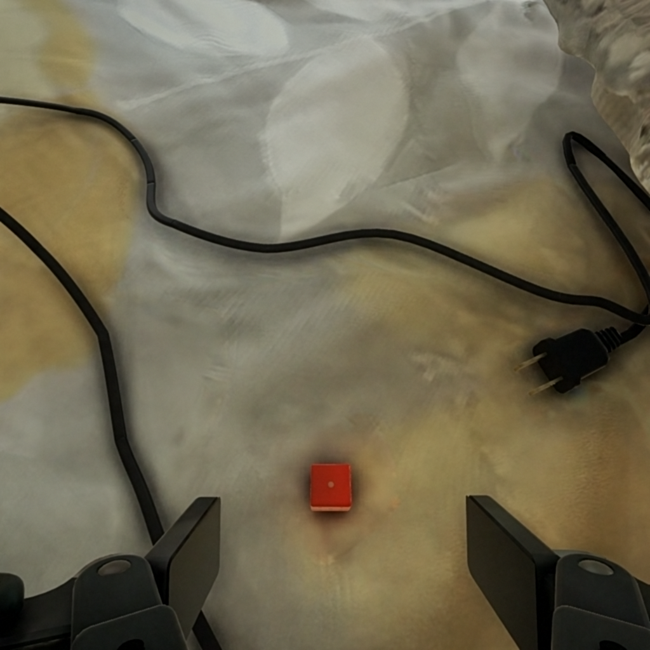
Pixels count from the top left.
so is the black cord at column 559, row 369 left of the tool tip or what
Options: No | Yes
No
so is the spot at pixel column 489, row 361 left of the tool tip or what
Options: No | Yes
No
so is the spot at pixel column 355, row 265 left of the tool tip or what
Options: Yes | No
No
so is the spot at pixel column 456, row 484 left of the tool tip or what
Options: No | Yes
No
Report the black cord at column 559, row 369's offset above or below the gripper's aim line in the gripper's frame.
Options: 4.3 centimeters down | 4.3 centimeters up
4.3 centimeters up
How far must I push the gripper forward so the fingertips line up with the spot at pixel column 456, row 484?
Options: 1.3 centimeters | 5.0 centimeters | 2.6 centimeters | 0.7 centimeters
5.0 centimeters
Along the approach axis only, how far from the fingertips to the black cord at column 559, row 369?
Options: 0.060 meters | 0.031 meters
0.060 meters
